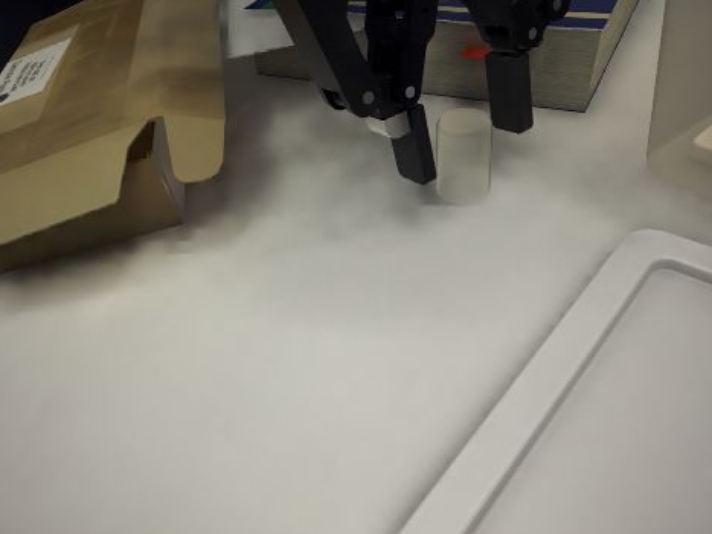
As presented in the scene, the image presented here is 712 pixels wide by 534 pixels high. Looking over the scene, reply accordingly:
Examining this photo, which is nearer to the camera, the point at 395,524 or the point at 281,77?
the point at 395,524

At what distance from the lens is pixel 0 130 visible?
0.283 meters

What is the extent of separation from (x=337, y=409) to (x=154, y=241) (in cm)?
14.7

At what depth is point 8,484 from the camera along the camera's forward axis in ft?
0.622

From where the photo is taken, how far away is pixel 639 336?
19.1 centimetres

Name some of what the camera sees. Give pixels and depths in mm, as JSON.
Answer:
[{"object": "small translucent cylinder", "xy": [470, 165], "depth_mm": 252}, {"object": "brown cardboard box", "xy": [144, 69], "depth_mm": 284}]

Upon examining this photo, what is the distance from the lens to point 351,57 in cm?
19.8

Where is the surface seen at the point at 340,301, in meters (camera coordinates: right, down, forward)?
(-0.007, 0.015, 0.233)

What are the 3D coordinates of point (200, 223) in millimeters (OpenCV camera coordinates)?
(-85, -24, 285)

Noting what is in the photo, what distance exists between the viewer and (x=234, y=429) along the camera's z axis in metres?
0.195

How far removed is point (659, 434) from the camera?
6.54 inches

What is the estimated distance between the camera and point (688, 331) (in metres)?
0.190

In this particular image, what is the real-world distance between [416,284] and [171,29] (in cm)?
22.5

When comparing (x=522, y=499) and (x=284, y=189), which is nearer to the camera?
(x=522, y=499)

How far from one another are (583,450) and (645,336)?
0.051 m

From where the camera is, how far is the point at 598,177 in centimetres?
26.9

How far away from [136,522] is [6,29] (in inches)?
65.87

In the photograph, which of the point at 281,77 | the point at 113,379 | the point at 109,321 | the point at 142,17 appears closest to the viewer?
the point at 113,379
